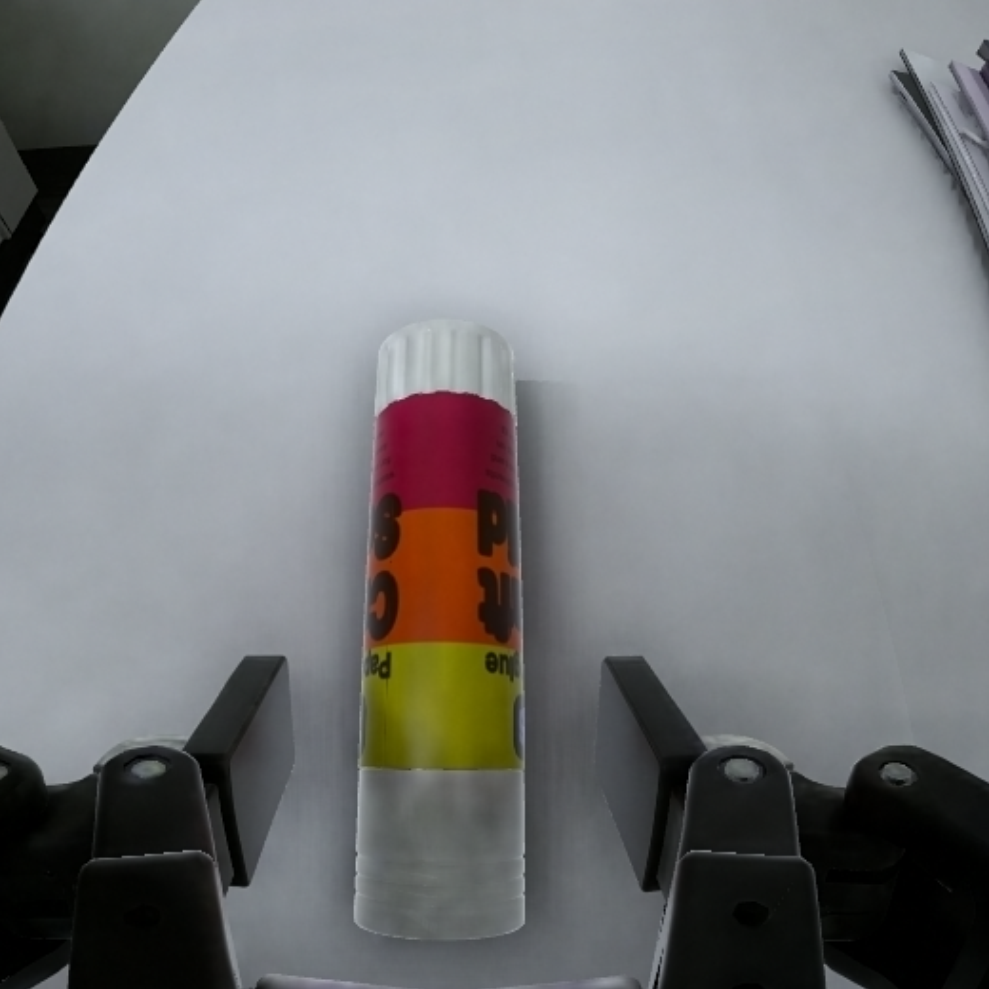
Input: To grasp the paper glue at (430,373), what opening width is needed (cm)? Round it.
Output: Approx. 3 cm
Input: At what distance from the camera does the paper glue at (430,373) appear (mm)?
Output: Approx. 138 mm
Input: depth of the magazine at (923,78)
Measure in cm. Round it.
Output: Approx. 23 cm
